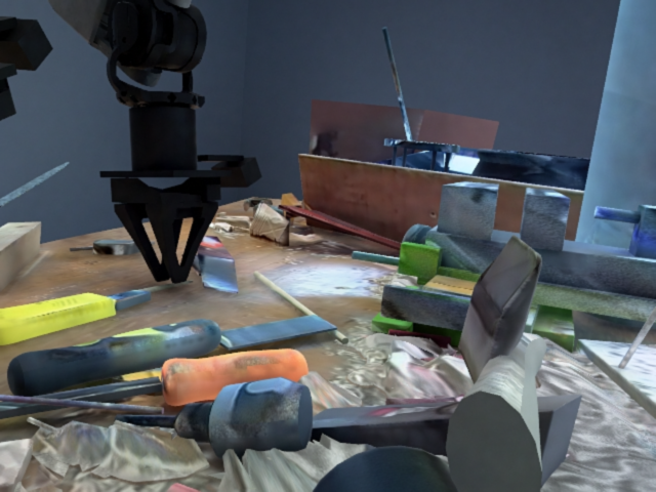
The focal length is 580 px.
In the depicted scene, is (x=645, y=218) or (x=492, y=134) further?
(x=492, y=134)

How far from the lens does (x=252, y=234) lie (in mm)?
791

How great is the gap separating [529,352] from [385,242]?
47.2cm

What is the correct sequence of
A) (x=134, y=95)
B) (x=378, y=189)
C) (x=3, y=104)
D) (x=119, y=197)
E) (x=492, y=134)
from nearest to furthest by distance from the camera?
(x=3, y=104), (x=134, y=95), (x=119, y=197), (x=378, y=189), (x=492, y=134)

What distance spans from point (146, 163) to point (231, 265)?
16.9 cm

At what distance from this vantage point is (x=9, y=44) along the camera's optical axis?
1.207 ft

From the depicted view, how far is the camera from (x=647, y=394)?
1.097ft

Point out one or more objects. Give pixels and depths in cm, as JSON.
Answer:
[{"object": "small screwdriver", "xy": [161, 411], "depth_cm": 27.3}]

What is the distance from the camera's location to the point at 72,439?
0.885 ft

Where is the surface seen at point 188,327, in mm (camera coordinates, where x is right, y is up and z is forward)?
(-90, -52, 371)

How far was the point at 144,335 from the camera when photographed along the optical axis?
0.350m

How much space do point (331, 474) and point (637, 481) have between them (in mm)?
157

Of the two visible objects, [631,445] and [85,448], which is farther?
[631,445]

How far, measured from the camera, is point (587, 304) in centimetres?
45.3

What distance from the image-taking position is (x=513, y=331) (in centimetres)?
23.1

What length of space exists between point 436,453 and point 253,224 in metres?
0.573

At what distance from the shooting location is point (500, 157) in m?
0.722

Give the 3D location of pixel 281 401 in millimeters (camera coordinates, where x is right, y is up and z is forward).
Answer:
(-21, -69, 255)
